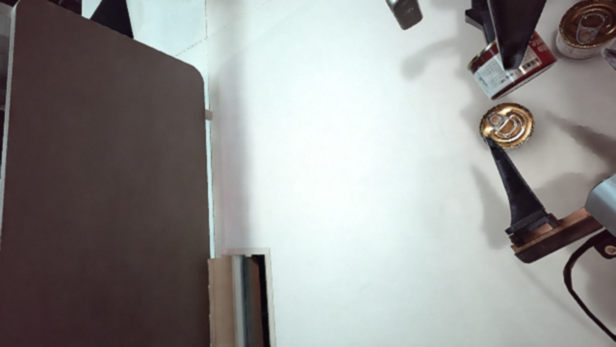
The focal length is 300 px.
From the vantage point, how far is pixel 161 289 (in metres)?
0.54

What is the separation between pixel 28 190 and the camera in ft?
1.33

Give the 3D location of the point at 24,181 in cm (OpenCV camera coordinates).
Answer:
(-37.7, 1.1, 40.4)

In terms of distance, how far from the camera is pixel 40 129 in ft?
1.40

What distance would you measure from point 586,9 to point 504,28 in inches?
7.37

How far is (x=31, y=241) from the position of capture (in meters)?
0.40

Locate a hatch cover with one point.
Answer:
(225, 321)

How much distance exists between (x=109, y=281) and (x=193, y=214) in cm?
18.6

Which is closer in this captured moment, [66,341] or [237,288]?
[66,341]

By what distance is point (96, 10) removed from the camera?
108.5 centimetres

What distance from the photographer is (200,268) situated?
612 mm

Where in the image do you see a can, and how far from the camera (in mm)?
(489, 80), 253 mm

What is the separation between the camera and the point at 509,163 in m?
0.23

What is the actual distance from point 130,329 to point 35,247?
7.43 inches

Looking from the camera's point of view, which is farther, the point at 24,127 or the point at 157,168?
the point at 157,168

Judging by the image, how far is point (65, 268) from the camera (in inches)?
16.83

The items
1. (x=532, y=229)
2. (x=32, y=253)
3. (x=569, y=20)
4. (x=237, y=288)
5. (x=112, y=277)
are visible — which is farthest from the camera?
(x=237, y=288)

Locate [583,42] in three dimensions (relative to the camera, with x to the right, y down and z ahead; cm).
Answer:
(29.4, -13.9, 32.4)

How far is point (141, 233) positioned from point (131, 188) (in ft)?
0.26
